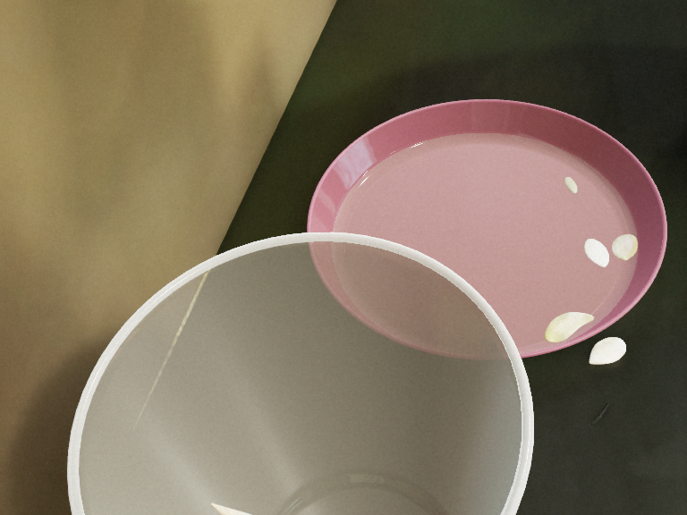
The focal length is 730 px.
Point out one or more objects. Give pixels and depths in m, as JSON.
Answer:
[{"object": "loose seed", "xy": [606, 350], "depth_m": 0.348}, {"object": "pink plate", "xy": [494, 214], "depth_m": 0.410}]

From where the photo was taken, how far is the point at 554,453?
322mm

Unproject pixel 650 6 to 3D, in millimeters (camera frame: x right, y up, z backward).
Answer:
(220, 180, -526)

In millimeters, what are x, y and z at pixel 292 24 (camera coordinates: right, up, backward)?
(-35, 158, -498)

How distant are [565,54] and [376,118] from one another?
0.461 feet

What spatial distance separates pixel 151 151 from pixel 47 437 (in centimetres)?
13.5

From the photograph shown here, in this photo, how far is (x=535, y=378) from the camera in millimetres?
347

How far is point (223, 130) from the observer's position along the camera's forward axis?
1.364 ft

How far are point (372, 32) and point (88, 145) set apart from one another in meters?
0.31

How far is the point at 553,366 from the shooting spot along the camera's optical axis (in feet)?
1.15

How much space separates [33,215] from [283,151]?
0.22 m

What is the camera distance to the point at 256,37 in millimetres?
444

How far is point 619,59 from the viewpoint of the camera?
19.37 inches

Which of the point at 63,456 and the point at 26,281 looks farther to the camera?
the point at 63,456

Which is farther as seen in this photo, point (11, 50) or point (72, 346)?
point (72, 346)

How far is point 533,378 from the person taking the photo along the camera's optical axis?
347 millimetres

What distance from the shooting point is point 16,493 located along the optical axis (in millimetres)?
281

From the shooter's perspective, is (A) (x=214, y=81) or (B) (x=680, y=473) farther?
(A) (x=214, y=81)
